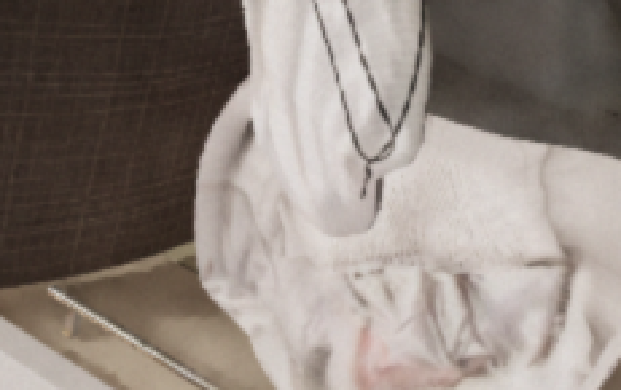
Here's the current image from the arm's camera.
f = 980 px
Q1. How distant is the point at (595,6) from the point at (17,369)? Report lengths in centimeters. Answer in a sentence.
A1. It comes to 57.8 centimetres.

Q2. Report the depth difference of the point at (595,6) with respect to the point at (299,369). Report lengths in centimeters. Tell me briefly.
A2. Looks like -51.1 centimetres.

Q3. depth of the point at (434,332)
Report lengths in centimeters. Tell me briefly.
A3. Roughly 68.6 centimetres from the viewpoint.

